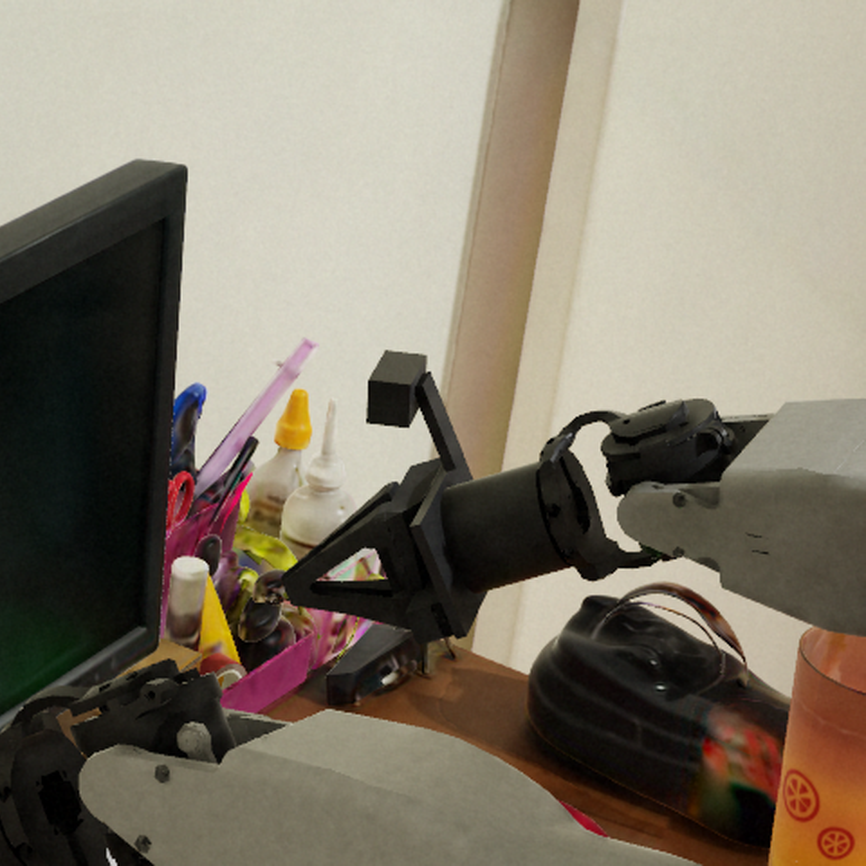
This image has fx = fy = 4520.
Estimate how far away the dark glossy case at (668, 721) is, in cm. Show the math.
True span ~ 11.1 cm
Edges: (633, 791), (722, 615)
Apparent span = sqrt((722 - 633)**2 + (791 - 615)**2) = 197 px
Distance = focal length * true span / apparent span = 4520 * 11.1 / 197 = 254.7 cm
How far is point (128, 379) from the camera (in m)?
2.263
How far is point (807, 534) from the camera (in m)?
2.217
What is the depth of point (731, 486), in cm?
222.6
